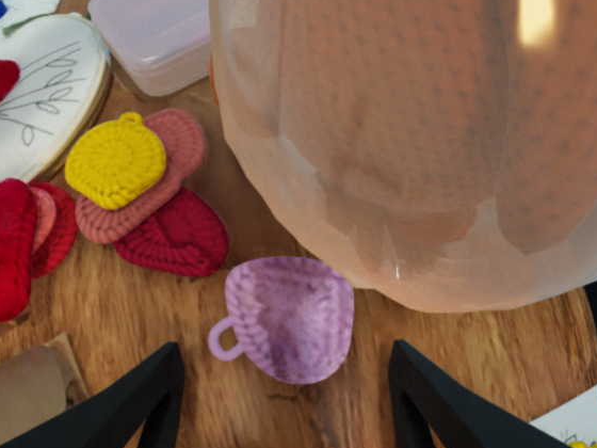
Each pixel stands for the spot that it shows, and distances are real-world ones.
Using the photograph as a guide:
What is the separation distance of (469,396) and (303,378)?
0.062 meters

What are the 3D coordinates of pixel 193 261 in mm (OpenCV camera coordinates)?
(-38, 14, 135)

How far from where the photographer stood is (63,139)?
15.6 cm

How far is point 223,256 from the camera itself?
13.8 centimetres

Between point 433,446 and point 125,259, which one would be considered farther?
point 125,259

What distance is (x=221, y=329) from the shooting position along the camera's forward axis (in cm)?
12.5

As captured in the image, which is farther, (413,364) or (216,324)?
(216,324)

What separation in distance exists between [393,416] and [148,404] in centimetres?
6.8

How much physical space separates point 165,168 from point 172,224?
0.024m

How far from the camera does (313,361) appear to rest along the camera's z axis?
0.120 m

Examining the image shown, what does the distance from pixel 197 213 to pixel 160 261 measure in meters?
0.024

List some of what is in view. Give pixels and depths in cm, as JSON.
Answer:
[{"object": "lilac crocheted applique", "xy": [308, 302], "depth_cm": 12.8}]

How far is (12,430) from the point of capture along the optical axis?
8.9 centimetres

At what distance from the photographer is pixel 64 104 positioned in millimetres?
161

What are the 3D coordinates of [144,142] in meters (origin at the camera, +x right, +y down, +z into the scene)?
(-0.061, -0.033, 0.142)

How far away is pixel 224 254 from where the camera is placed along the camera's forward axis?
0.138 m

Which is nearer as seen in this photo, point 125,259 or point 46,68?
point 125,259

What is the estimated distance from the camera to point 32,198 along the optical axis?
0.424ft
